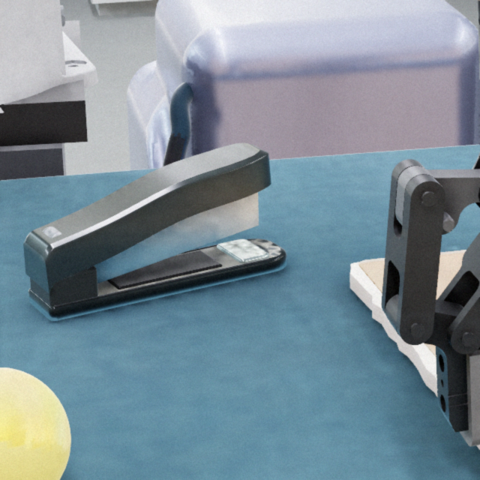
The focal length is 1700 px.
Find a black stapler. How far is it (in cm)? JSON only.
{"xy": [182, 204], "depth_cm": 76.5}
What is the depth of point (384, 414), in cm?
66.1
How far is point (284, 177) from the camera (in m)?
0.930
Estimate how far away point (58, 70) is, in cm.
102.8
